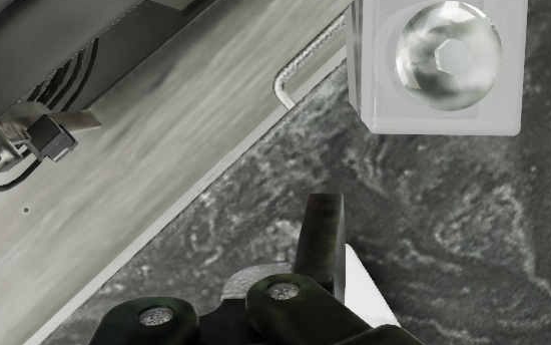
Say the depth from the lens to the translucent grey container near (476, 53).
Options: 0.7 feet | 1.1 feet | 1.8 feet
0.7 feet

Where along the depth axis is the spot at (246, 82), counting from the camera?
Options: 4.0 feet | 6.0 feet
4.0 feet

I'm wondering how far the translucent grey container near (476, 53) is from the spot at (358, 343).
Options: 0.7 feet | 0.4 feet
0.4 feet

